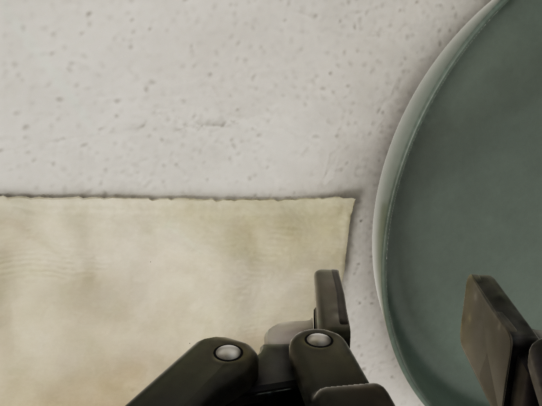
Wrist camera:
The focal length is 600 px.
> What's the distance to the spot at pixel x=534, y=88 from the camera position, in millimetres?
265 mm.
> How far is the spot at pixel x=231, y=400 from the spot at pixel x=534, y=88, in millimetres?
217 mm.
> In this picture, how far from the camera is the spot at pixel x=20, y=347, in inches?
9.0 in.
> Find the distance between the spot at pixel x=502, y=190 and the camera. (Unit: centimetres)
27.6 cm.
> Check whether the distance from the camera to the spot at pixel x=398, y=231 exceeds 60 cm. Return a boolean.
False
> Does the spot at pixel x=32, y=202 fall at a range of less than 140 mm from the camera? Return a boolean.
False
